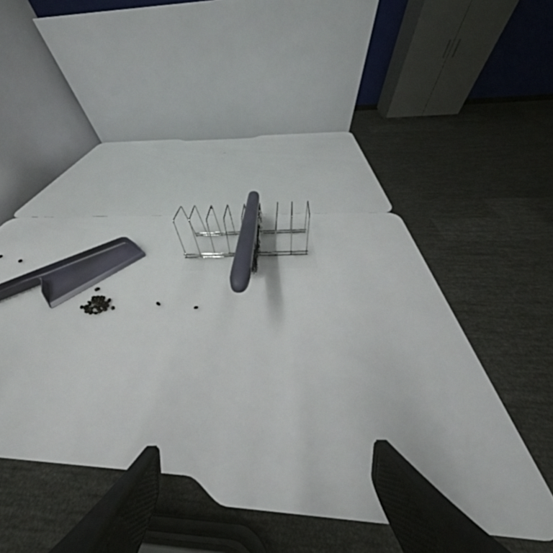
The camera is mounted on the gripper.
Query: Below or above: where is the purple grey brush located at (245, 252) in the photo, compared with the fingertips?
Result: above
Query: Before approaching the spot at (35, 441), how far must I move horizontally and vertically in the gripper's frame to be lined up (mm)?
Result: left 338 millimetres, down 198 millimetres
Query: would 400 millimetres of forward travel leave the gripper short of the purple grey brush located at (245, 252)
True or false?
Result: false
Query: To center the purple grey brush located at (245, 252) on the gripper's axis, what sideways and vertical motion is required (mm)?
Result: left 23 millimetres, up 81 millimetres
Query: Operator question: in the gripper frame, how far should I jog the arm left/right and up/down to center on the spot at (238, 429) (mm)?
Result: left 32 millimetres, down 175 millimetres
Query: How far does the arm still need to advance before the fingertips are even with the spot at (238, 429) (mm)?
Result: 198 millimetres
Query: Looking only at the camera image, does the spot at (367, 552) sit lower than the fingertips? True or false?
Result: true
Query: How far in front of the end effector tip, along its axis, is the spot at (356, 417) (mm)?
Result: 201 millimetres
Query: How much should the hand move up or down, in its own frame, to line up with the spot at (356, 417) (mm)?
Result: down 158 millimetres
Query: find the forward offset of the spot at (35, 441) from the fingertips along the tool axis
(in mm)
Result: 201 millimetres
